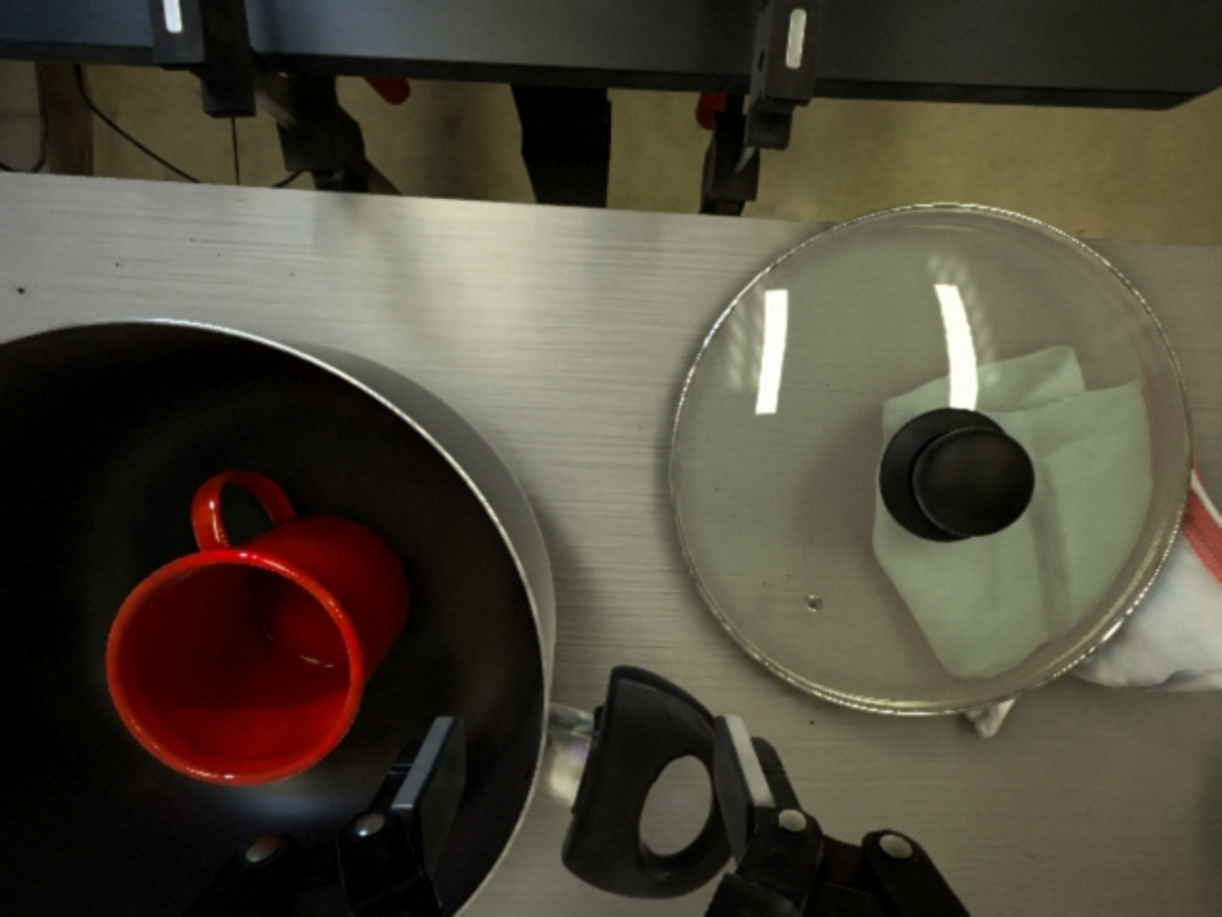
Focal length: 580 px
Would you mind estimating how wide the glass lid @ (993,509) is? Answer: roughly 24.7 cm
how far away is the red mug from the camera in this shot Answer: roughly 24.8 cm
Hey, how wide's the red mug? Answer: roughly 8.5 cm
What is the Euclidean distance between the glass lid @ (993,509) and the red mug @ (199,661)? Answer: roughly 33.4 cm
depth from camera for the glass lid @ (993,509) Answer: roughly 23.2 cm
